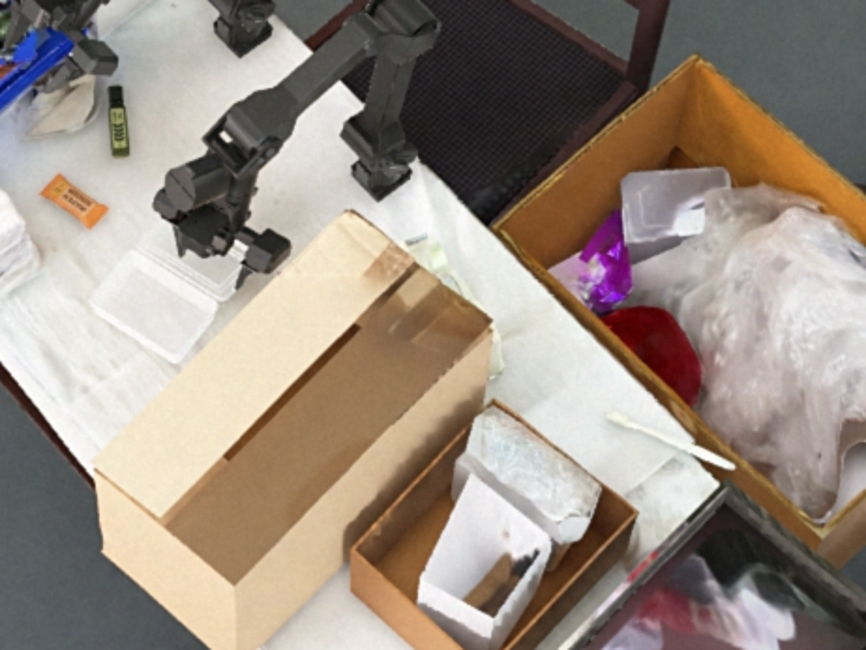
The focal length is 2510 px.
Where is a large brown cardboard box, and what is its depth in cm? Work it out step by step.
Pixel: (313, 399)
Edge pixels: (142, 586), (444, 284)
Span in the image = sqrt((444 - 142)^2 + (586 - 284)^2) = 427 px
Physical span ≈ 55.4 cm
Depth = focal length * physical span / span in the image = 2510 * 55.4 / 427 = 325.7 cm
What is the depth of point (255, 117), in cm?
314.5
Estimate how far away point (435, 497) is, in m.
3.34
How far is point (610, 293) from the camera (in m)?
3.71
